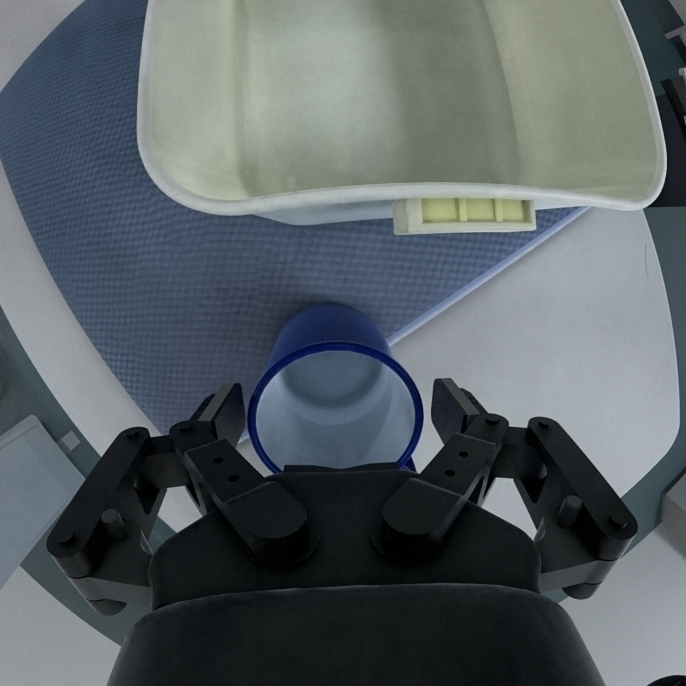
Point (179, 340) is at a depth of 21.1 cm.
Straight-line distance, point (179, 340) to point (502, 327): 23.5 cm.
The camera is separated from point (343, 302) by 21.0 cm.
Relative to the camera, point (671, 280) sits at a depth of 100.9 cm.
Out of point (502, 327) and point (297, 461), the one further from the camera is point (502, 327).
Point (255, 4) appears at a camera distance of 14.6 cm.
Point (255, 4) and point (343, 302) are 22.9 cm apart.
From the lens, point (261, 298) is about 20.7 cm away.
